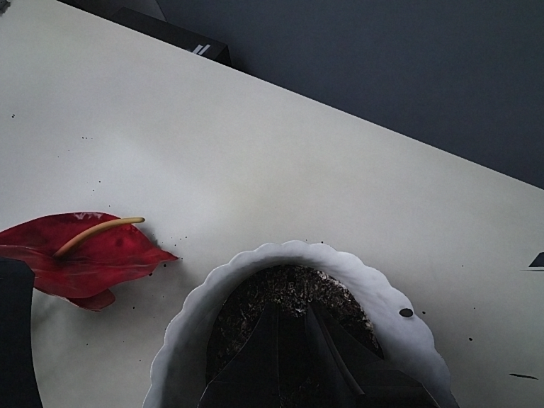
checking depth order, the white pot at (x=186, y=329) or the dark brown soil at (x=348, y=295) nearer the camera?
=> the white pot
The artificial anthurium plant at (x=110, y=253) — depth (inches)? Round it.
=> 5 inches
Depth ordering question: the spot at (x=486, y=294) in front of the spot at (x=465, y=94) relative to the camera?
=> yes
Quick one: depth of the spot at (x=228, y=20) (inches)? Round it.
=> 20 inches
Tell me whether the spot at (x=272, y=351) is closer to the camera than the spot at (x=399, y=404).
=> no
